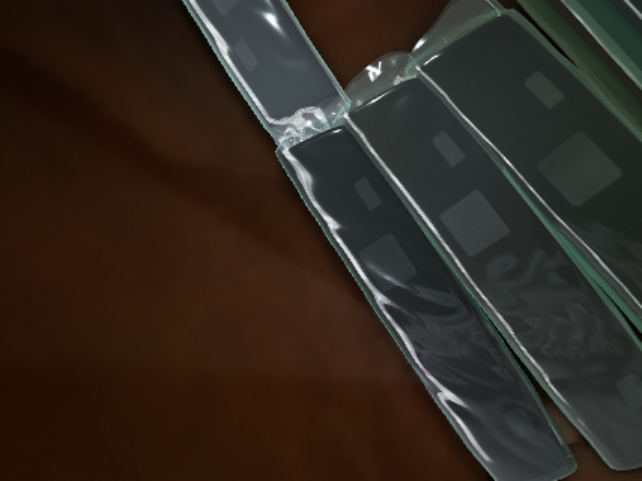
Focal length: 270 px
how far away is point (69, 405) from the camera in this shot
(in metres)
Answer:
0.046 m.
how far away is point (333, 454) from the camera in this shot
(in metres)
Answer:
0.084 m.
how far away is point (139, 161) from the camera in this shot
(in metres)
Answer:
0.088 m.
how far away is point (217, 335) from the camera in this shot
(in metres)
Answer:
0.075 m.
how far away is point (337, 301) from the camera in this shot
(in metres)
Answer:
0.149 m.
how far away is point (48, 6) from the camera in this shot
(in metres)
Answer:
0.092 m.
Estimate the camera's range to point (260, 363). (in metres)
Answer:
0.082 m.
